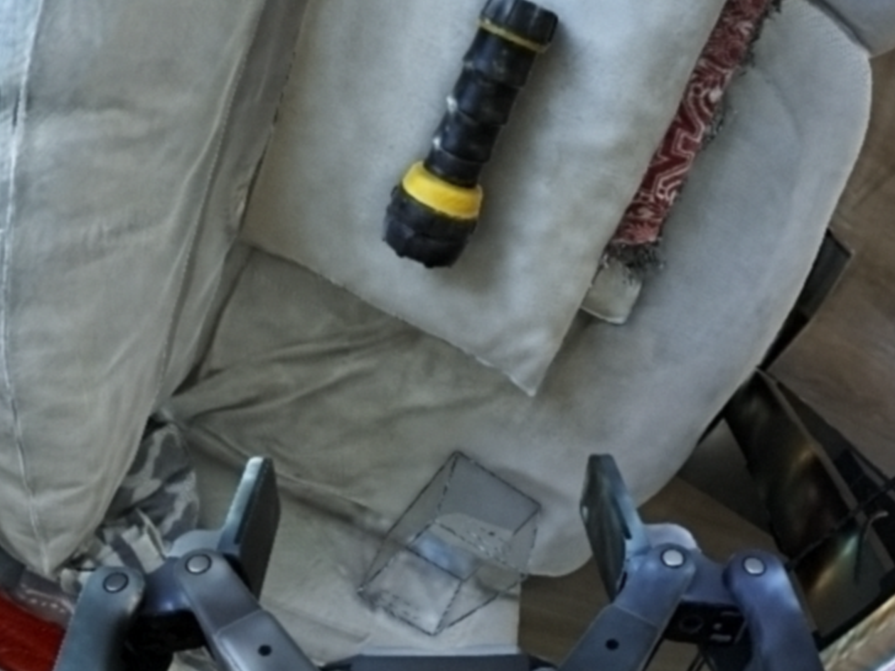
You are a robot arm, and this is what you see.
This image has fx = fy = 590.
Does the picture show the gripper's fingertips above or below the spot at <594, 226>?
In the picture, the gripper's fingertips are below the spot at <594, 226>.
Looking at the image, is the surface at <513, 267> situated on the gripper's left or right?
I'd say right.
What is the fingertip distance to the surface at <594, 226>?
Close to 35.6 cm.
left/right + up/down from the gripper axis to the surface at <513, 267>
It's 7.1 cm to the right and 4.8 cm down.
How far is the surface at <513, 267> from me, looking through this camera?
The depth is 47.9 cm.
